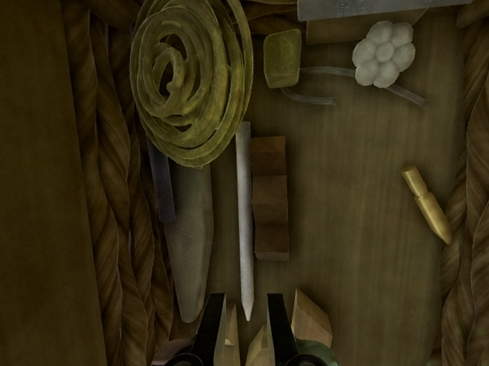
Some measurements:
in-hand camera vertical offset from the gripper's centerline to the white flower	up 4.6 in
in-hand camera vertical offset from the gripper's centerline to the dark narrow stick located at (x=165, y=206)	up 1.7 in
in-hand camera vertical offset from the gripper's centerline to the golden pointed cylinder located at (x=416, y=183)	up 2.2 in
